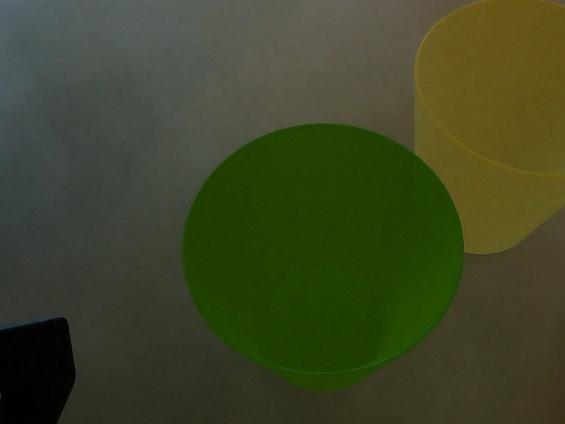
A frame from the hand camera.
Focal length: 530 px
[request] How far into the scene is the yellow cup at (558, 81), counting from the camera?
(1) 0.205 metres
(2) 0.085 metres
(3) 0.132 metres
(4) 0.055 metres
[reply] 1
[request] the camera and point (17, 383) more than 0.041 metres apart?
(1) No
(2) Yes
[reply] 2
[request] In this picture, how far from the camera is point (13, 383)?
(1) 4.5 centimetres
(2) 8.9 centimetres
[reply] 2
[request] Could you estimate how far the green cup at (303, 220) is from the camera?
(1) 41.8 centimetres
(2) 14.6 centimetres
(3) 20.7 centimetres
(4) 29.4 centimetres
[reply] 3
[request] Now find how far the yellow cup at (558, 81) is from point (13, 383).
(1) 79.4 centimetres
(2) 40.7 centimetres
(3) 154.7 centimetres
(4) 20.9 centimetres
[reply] 4
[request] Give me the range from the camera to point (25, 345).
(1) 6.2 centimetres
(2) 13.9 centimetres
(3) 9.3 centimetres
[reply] 3
